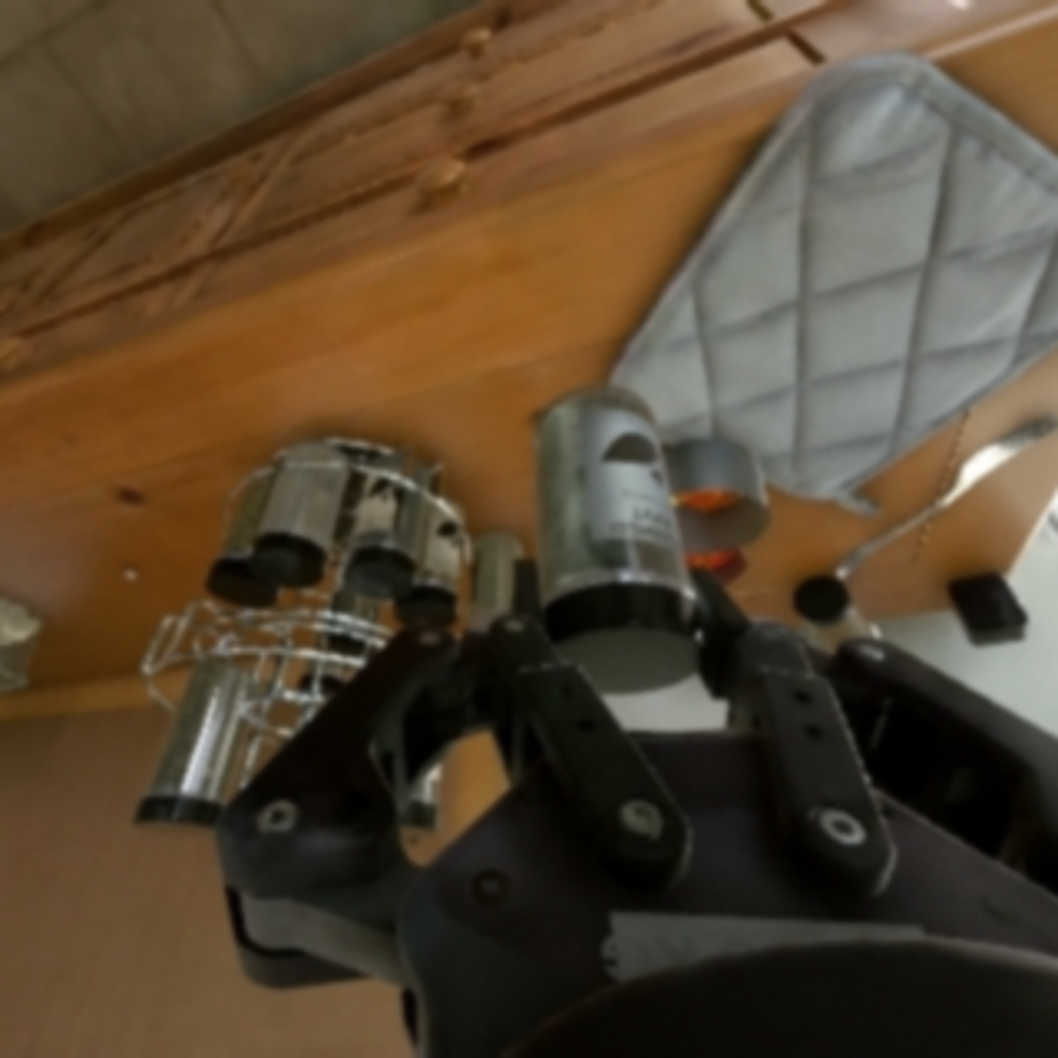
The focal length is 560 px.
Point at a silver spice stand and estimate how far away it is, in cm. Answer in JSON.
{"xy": [355, 447], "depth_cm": 39.1}
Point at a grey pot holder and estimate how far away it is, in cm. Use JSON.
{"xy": [857, 292], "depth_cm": 28.2}
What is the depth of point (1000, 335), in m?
0.30
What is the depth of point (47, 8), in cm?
88.0
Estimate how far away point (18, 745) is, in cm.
75.1
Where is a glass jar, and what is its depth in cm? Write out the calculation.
Position in the image: (586, 467)
Opposite edges: (536, 497), (670, 489)
Size in the image = √((670 − 536)² + (497 − 489)²) = 134 px
Actual size ≈ 4.0 cm
Depth = focal length × actual size ÷ size in the image = 560 × 4.0 ÷ 134 = 16.7 cm
